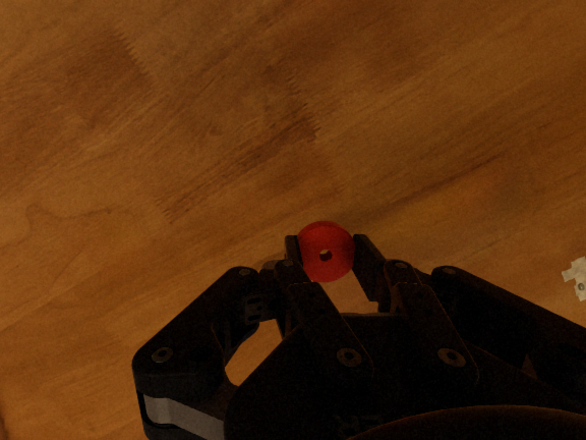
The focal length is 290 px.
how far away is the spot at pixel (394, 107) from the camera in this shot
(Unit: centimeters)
20.8 centimeters from the camera.
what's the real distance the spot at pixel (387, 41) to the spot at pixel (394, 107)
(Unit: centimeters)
My estimate is 4.2 centimeters.
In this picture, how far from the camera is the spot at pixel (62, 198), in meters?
The camera is 0.208 meters from the spot at pixel (62, 198).
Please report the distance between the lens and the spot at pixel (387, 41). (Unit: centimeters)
Roughly 19.3 centimeters from the viewpoint.
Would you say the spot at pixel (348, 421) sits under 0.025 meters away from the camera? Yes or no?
no
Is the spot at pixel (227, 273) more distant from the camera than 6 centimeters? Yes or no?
yes
